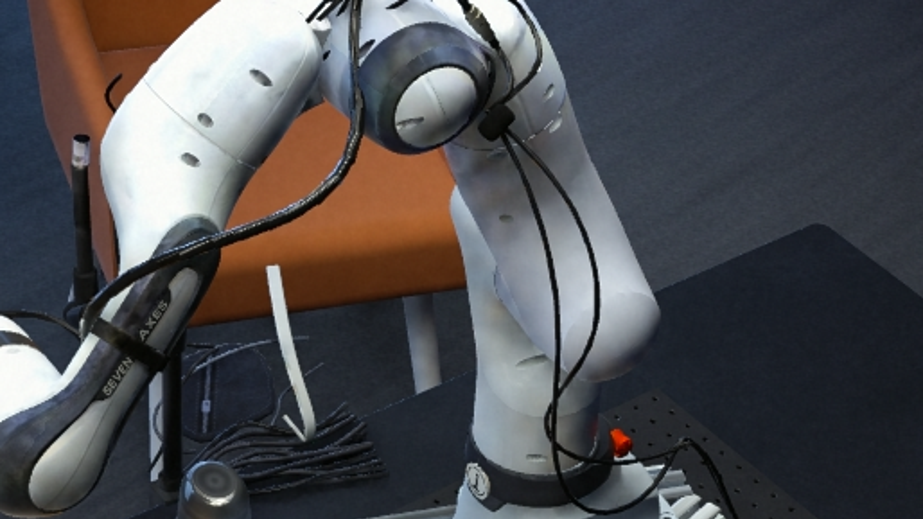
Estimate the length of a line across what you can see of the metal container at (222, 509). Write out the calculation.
Physical size ≈ 7.2 cm
Edge pixels: (176, 517), (249, 506)
Size in pixels = √((249 - 176)² + (517 - 506)²) = 74 px
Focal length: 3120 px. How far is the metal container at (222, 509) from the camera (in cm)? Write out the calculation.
Depth = focal length × physical size / size in pixels = 3120 × 7.2 / 74 = 303.6 cm
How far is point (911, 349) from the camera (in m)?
3.28
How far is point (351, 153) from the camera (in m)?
2.30
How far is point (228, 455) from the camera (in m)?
4.14
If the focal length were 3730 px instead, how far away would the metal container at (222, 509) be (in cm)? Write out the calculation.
Depth = focal length × physical size / size in pixels = 3730 × 7.2 / 74 = 362.9 cm
